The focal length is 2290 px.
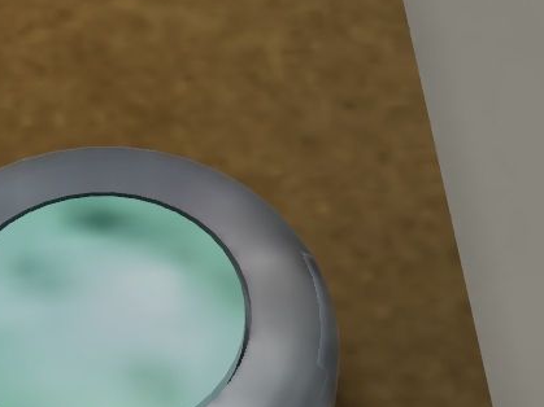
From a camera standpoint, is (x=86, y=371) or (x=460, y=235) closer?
(x=86, y=371)

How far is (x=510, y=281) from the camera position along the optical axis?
1.824 ft

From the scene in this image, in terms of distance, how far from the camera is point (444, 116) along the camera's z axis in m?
0.586

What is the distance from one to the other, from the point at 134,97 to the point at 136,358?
3.57 inches

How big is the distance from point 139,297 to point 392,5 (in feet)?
0.363

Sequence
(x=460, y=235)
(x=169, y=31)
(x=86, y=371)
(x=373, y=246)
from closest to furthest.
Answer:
1. (x=86, y=371)
2. (x=373, y=246)
3. (x=169, y=31)
4. (x=460, y=235)

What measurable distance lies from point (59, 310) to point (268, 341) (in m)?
0.031

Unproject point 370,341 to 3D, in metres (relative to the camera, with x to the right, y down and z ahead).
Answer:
(0.017, 0.023, 0.386)

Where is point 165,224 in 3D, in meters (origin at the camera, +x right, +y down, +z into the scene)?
(-0.016, 0.003, 0.351)

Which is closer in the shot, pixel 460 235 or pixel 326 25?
pixel 326 25

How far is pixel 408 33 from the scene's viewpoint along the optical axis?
426 mm

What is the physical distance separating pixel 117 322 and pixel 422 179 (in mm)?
86

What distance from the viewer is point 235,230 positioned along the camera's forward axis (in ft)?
1.158

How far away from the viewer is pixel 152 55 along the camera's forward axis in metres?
0.422

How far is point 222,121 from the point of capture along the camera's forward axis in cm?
41.3

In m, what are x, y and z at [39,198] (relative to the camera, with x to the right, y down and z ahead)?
(-0.036, -0.001, 0.356)

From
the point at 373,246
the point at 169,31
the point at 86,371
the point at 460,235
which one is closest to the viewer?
the point at 86,371

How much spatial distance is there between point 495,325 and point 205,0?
0.151m

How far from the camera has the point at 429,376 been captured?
382 mm

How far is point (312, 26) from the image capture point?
1.400 feet

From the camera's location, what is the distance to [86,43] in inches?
16.66

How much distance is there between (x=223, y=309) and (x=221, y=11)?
0.330 feet
